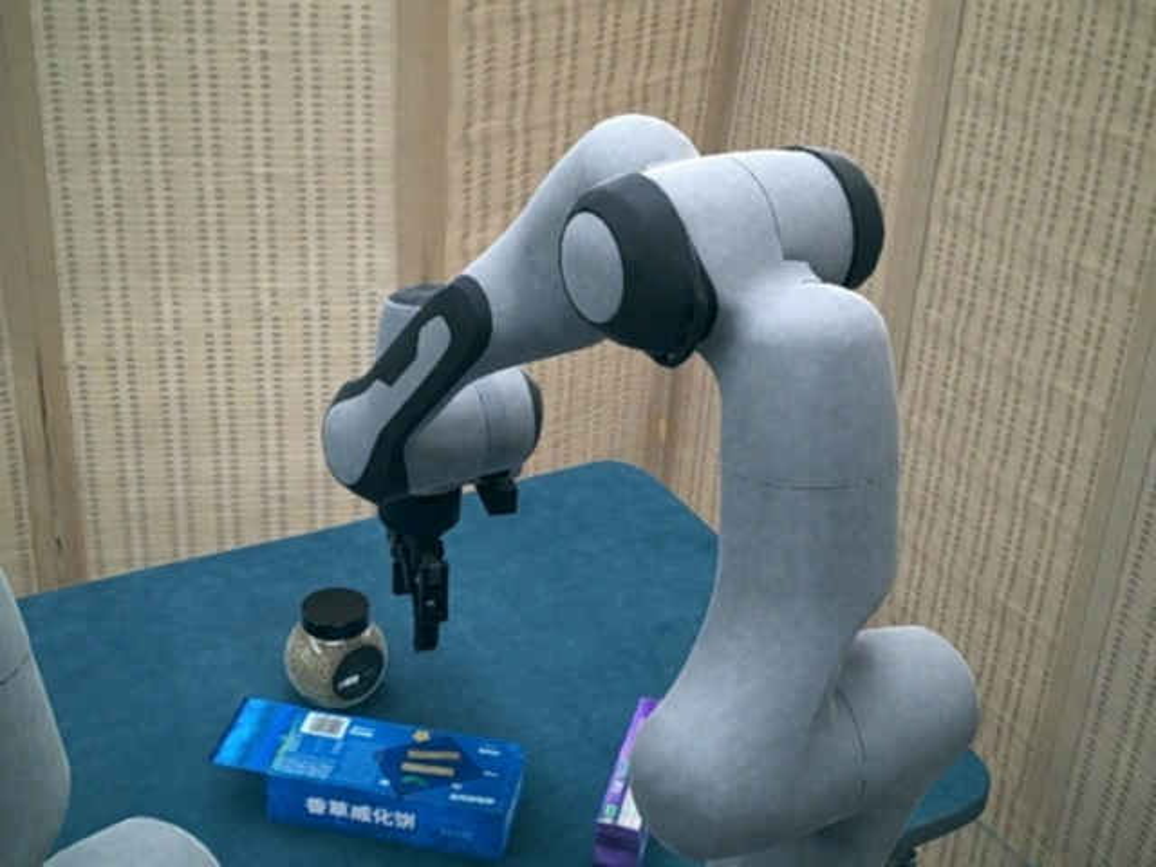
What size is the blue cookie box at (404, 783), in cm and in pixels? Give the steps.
True size ≈ 27.5 cm
Edge pixels: (213, 750), (518, 804)
Apparent size = √((518 − 213)² + (804 − 750)²) = 310 px
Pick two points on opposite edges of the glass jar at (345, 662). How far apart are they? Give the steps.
True size ≈ 9.8 cm
Edge pixels: (284, 662), (386, 662)
Apparent size = 386 − 284 = 102 px
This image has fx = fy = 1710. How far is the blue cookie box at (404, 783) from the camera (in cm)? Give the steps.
Depth = focal length × true size / apparent size = 1710 × 27.5 / 310 = 151.7 cm
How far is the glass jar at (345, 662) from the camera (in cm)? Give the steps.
Depth = focal length × true size / apparent size = 1710 × 9.8 / 102 = 164.3 cm
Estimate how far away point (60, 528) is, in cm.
233.5
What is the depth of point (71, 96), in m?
2.08
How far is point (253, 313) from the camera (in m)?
2.24
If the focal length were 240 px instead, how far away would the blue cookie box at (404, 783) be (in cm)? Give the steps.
Depth = focal length × true size / apparent size = 240 × 27.5 / 310 = 21.3 cm
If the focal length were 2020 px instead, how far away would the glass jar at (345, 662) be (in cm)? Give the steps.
Depth = focal length × true size / apparent size = 2020 × 9.8 / 102 = 194.1 cm
